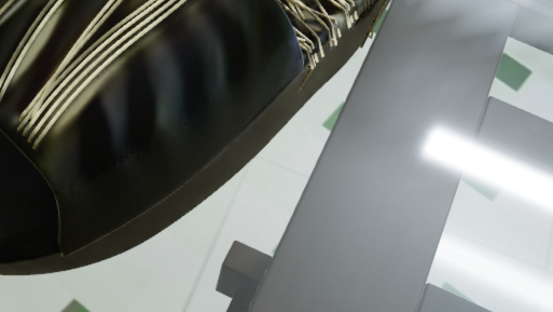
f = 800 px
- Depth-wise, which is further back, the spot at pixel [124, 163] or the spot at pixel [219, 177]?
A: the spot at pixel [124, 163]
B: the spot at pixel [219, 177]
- B
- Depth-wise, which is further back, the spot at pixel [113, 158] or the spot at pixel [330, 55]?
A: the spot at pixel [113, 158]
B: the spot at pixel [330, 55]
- B
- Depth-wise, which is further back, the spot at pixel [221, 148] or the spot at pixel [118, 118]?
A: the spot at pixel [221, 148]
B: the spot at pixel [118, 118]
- A
